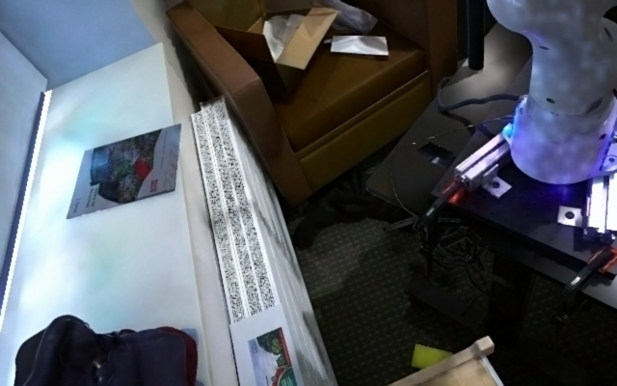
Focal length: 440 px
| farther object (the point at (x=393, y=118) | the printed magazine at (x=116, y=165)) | the point at (x=393, y=118) |
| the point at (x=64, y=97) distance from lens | 1.4 meters |
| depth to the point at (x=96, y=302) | 0.9 meters |
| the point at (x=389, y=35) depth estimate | 1.6 meters |
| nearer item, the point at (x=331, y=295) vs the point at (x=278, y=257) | the point at (x=278, y=257) |
